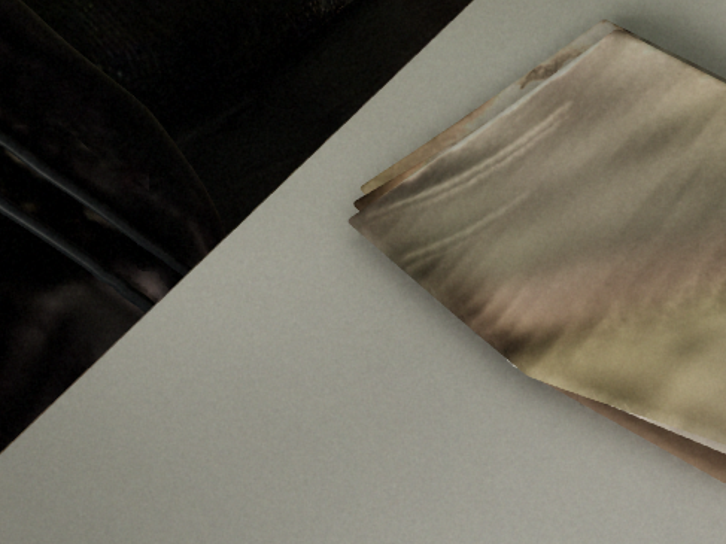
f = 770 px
Q: Compute the norm of the vector from point <17, 477> to point <322, 170>.
A. 19.8 inches
B. 8.7 inches
C. 13.1 inches
D. 5.7 inches
A: D. 5.7 inches
Q: Report the depth value at point <17, 477>.
A. 3.1 inches
B. 10.1 inches
C. 5.6 inches
A: B. 10.1 inches
Q: Am I right that point <322, 170> is closer to the camera than point <440, 215>, or not?
A. Yes
B. No
A: B. No
Q: How far from the camera would you say point <249, 368> is?
A. 19.8 inches
B. 10.0 inches
A: B. 10.0 inches
Q: What distance is point <340, 261> from the camera at?
A. 19.5 inches
B. 10.6 inches
A: B. 10.6 inches
Q: What is the Euclidean distance between point <301, 367> and point <440, 215>?
A. 1.2 inches
B. 0.6 inches
C. 2.6 inches
A: C. 2.6 inches
Q: Please tell me the depth of point <310, 342> as seen from the camera.
A. 3.5 inches
B. 5.9 inches
C. 2.0 inches
D. 10.0 inches
A: D. 10.0 inches
Q: Tell me the distance from the viewpoint to point <301, 367>.
A. 5.7 inches
B. 9.8 inches
A: B. 9.8 inches
